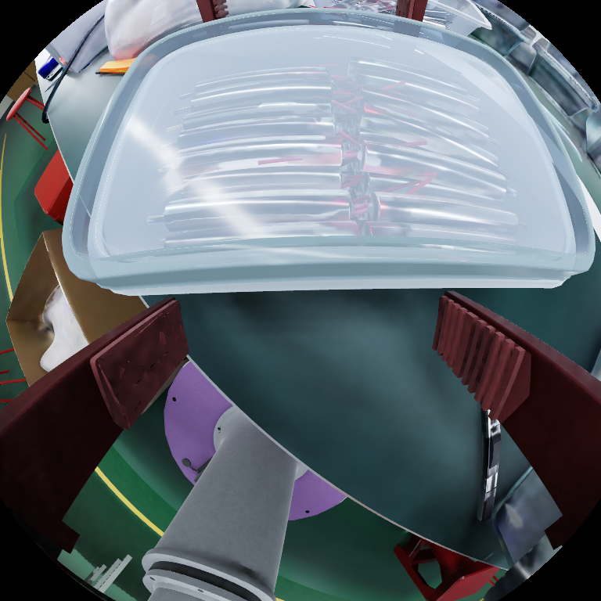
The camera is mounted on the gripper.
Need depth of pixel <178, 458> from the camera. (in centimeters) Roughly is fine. 54 centimeters
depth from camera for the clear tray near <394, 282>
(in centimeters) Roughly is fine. 5 centimeters
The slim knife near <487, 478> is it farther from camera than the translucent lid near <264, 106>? yes
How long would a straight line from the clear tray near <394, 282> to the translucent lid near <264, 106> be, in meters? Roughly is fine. 0.06 meters
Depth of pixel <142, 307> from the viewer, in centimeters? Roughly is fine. 60 centimeters
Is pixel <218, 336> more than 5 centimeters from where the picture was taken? yes
